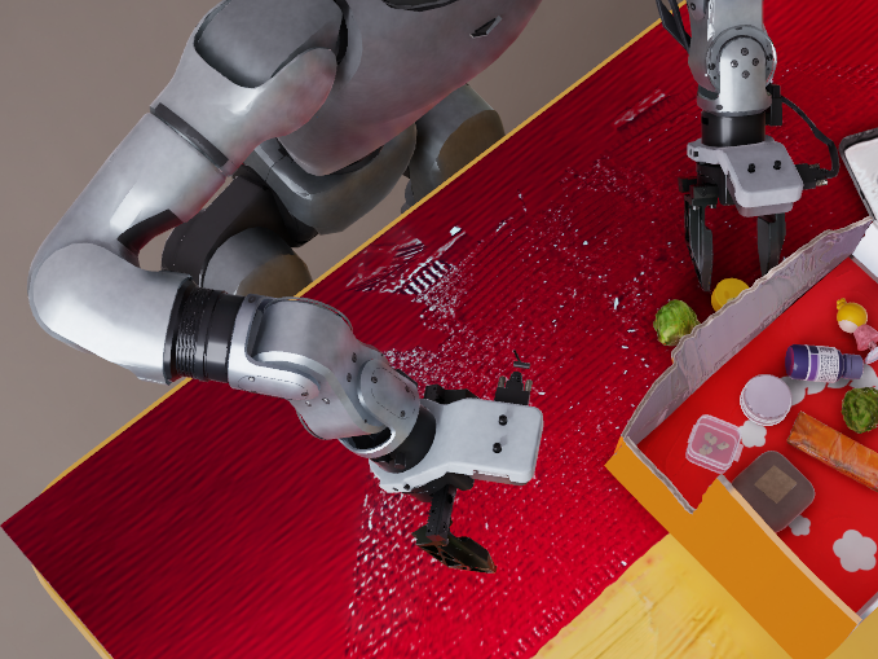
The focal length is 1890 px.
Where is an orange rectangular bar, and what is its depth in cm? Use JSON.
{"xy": [868, 471], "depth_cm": 143.3}
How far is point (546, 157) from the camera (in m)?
1.552
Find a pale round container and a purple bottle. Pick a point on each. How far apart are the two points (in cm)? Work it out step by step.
Pale round container: at (763, 402), depth: about 144.3 cm
Purple bottle: at (825, 370), depth: about 145.2 cm
Offset in the image plane: about 5.5 cm
Depth offset = 145.2 - 144.3 = 0.9 cm
Total distance = sqrt(offset in the image plane^2 + depth offset^2) = sqrt(5.5^2 + 0.9^2) = 5.6 cm
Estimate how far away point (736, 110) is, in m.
1.427
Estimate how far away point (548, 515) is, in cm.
140.5
